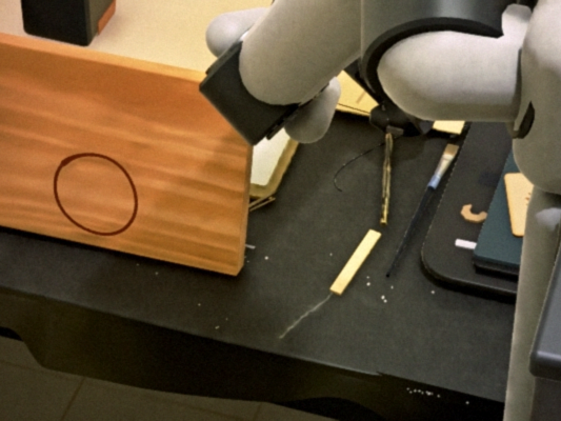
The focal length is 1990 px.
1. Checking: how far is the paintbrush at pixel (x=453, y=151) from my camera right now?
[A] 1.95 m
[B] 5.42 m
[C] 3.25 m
[A] 1.95 m
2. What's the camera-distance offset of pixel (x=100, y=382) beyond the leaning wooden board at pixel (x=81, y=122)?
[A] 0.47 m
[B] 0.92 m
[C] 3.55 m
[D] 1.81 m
[B] 0.92 m
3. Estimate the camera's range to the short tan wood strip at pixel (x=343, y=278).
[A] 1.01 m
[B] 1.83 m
[B] 1.83 m
